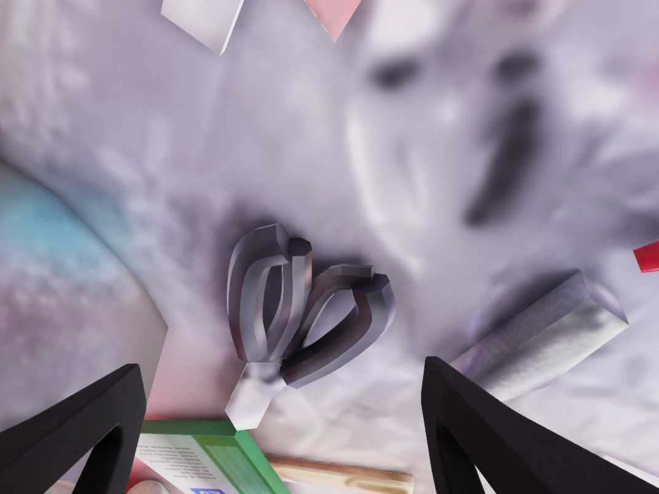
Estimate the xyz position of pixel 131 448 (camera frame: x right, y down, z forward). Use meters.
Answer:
(-0.047, 0.048, 0.114)

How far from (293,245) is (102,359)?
0.07 meters

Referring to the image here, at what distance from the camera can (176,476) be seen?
0.28m

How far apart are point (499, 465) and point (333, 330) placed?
104 mm

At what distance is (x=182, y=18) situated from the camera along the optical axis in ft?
0.35

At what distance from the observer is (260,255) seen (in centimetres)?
15.5

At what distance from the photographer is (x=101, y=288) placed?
17.5 cm

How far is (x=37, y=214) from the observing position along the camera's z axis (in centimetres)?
16.3

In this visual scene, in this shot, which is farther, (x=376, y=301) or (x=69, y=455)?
(x=376, y=301)

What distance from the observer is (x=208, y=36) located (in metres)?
0.11

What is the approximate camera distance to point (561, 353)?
0.533ft

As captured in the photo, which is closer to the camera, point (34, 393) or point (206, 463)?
point (34, 393)

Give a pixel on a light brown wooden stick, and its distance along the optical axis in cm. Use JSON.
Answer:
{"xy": [325, 476], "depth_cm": 26.5}

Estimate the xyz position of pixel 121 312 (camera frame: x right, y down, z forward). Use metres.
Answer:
(-0.077, 0.024, 0.180)

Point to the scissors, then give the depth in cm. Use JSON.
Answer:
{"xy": [266, 370], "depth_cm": 19.9}

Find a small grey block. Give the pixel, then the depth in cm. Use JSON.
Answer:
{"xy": [527, 339], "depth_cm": 16.1}

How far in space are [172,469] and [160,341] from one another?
12.1cm

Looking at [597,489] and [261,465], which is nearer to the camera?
[597,489]

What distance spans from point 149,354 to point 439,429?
0.13 metres

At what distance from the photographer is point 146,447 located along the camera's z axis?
26.9 centimetres
